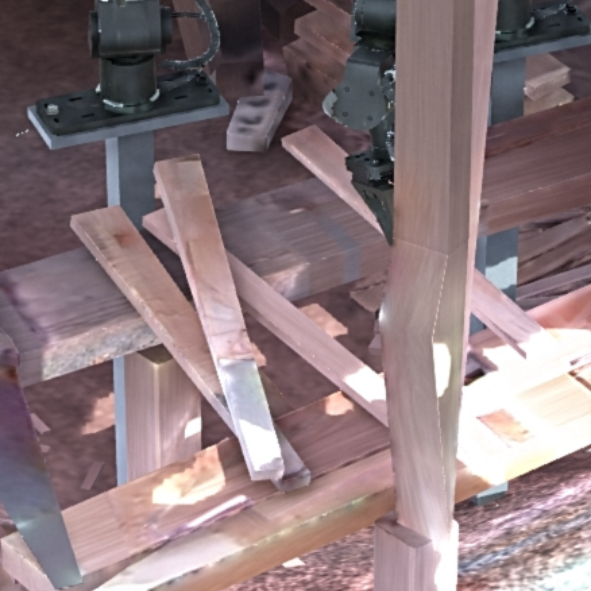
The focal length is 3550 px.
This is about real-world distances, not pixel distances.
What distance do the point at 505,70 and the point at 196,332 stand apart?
641 mm

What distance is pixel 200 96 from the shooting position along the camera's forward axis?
13.018 feet

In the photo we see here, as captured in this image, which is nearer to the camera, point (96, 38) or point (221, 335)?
point (221, 335)

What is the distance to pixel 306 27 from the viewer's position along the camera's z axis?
210.45 inches

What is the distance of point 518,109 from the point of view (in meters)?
4.153

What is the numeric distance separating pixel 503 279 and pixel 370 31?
27.00 inches

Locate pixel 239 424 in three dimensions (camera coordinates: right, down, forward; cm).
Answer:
(-5.5, 12.7, 351.0)

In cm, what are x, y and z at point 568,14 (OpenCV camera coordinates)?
(31.8, -32.7, 412.9)

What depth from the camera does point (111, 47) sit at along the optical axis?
12.701ft

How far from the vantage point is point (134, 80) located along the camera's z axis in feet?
12.854

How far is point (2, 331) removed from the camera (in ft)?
12.008

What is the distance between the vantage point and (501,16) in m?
4.067

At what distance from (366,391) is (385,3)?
0.397 meters

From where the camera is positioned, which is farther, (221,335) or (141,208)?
(141,208)

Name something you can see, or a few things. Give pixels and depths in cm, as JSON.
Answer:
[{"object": "wooden slat", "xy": [525, 331], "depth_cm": 357.4}]

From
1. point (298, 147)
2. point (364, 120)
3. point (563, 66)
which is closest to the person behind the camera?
point (364, 120)

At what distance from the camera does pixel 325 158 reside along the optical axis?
12.597 ft

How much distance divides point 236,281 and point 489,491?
0.804 metres
